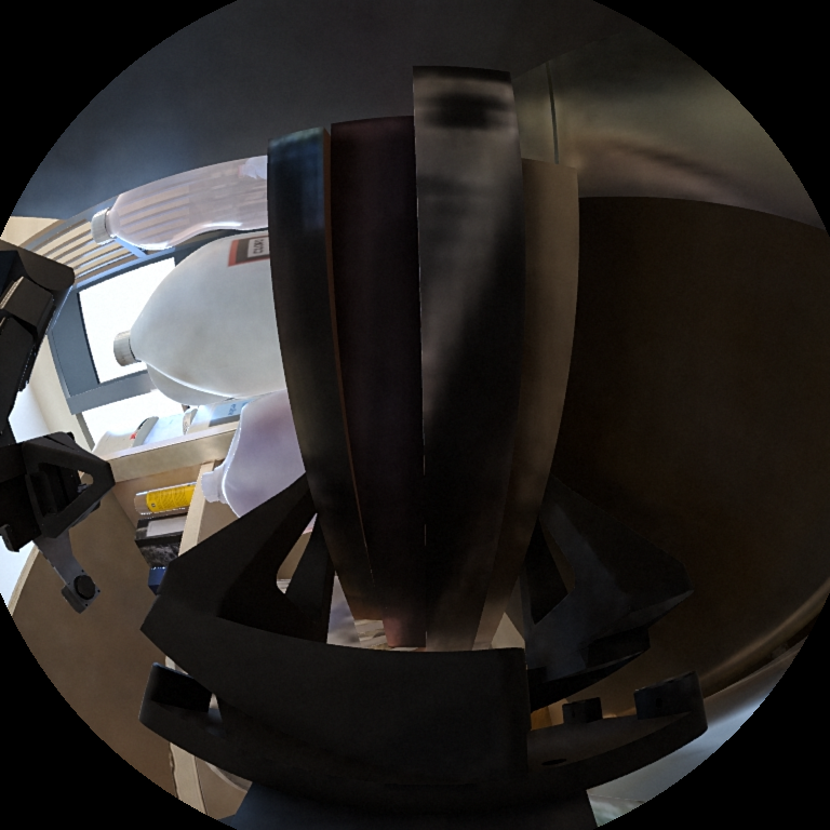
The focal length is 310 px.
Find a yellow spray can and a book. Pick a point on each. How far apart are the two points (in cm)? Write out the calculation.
Yellow spray can: at (181, 499), depth ≈ 56.5 cm
Book: at (454, 197), depth ≈ 4.4 cm
Difference across the image ≈ 60.2 cm
Depth difference = 56.5 - 4.4 = 52.1 cm
Straight-line distance = sqrt(difference across the image^2 + depth difference^2) = sqrt(60.2^2 + 52.1^2) = 79.6 cm
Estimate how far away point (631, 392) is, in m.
0.079
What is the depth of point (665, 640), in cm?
6.3
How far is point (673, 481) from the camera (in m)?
0.067
